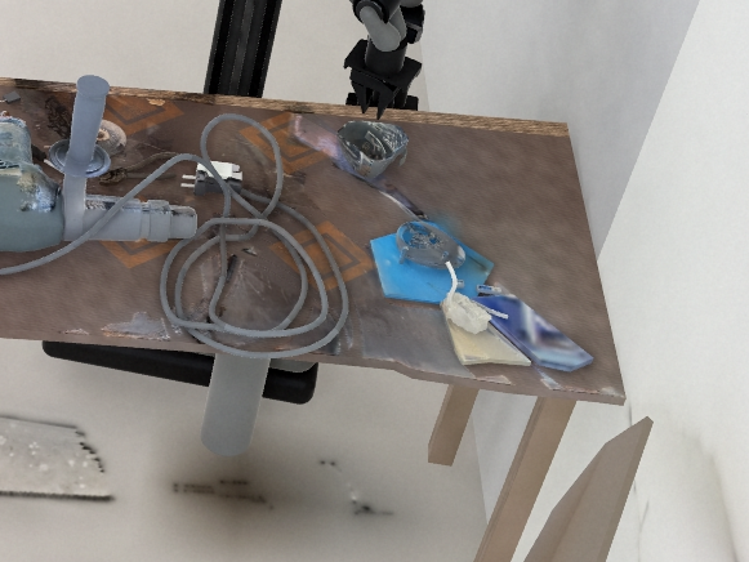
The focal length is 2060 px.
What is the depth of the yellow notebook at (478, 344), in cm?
291.2
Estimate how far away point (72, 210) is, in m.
2.864
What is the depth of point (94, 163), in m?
2.838
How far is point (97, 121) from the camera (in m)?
2.784
